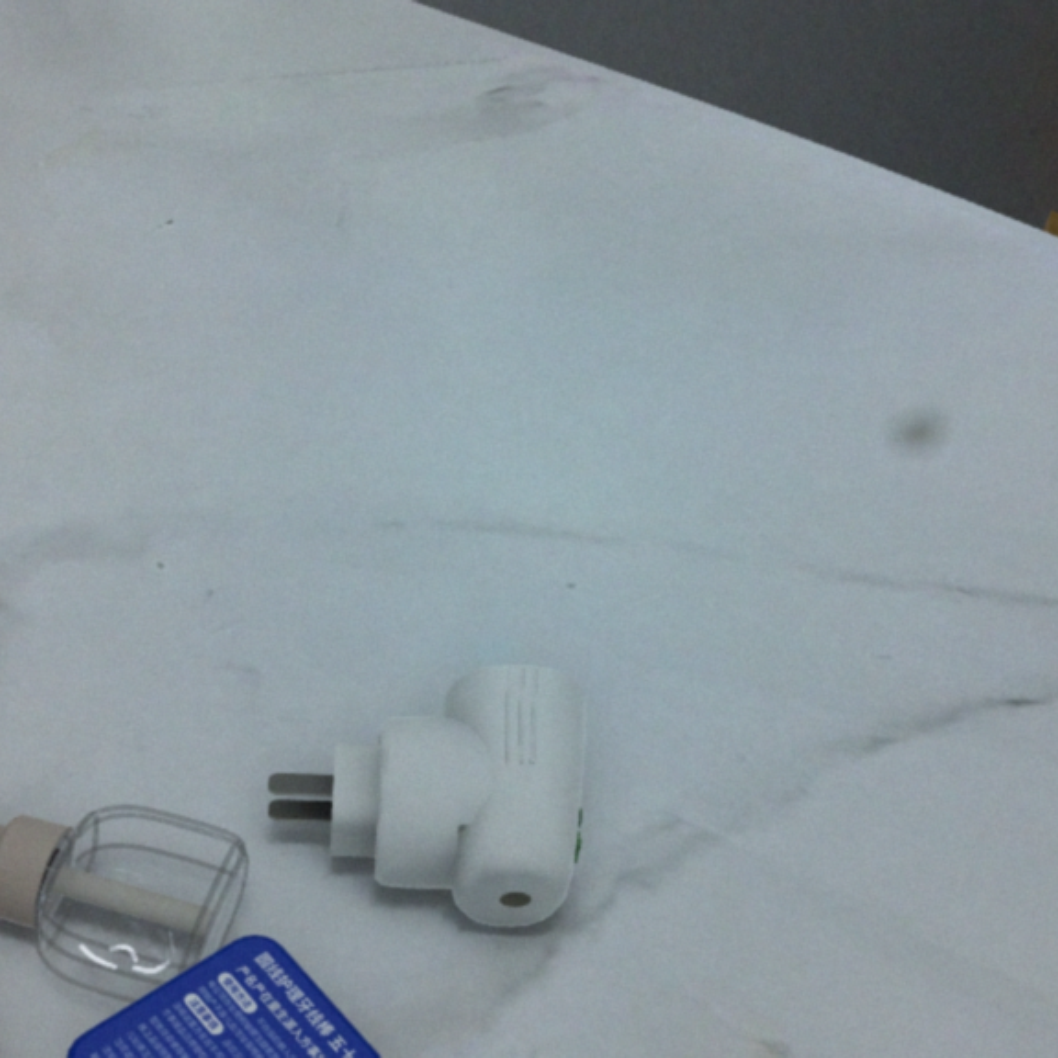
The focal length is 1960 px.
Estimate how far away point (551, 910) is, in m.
0.48
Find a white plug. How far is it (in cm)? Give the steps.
Pixel: (469, 831)
Opposite edges: (274, 795), (582, 795)
Span in the image = 582 − 274 = 308 px
Actual span ≈ 7.6 cm
Depth = focal length × actual span / span in the image = 1960 × 7.6 / 308 = 48.4 cm
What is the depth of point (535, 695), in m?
0.49
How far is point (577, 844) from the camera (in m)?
0.48
